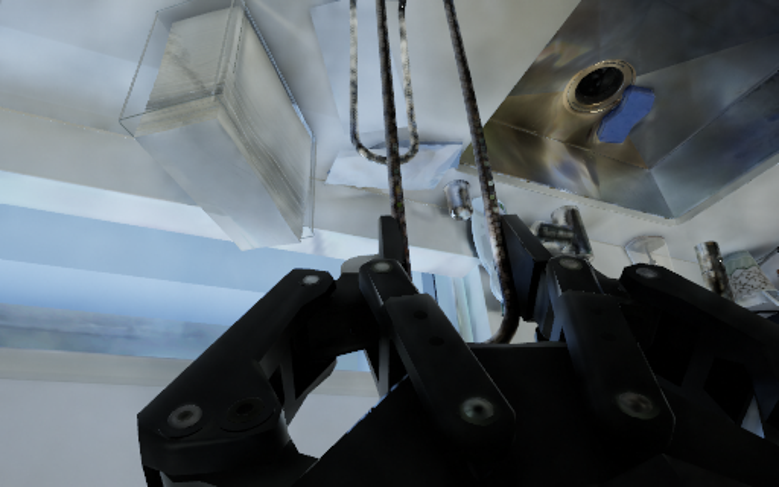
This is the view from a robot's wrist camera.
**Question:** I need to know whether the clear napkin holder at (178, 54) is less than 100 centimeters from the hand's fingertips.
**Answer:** Yes.

